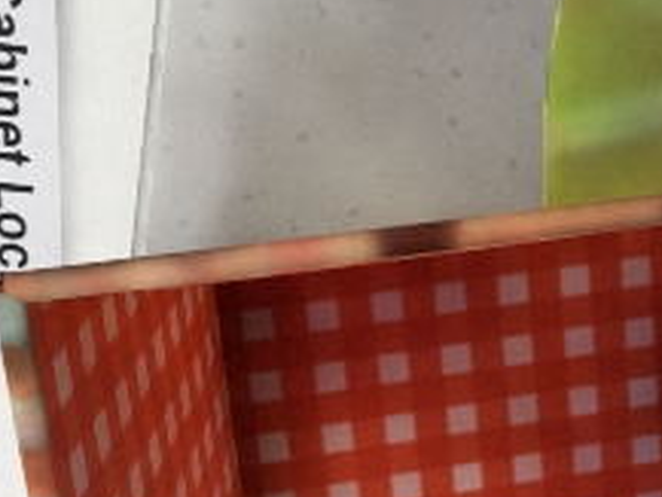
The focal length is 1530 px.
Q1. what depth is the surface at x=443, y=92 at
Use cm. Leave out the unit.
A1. 25.1

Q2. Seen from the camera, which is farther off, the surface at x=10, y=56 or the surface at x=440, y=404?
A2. surface at x=10, y=56

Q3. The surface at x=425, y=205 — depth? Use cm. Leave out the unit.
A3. 25.5

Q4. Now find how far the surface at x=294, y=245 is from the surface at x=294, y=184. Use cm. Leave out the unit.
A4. 10.4

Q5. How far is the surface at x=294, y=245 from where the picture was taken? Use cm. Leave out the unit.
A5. 14.9

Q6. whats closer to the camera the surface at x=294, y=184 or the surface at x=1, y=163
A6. surface at x=294, y=184

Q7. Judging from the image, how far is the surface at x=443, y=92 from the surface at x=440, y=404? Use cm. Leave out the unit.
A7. 5.2

